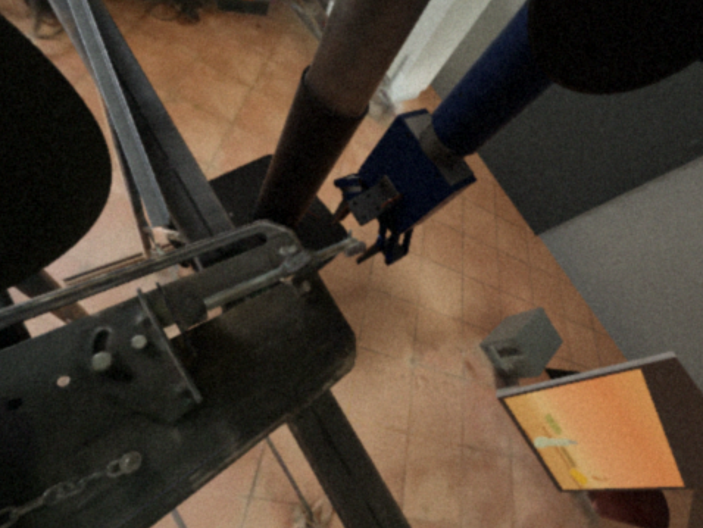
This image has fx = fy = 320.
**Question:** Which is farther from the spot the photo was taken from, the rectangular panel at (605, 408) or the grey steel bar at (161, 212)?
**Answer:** rectangular panel

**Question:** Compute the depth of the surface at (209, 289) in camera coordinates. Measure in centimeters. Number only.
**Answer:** 38.1

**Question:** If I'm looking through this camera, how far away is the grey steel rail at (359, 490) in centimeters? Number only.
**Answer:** 42.7

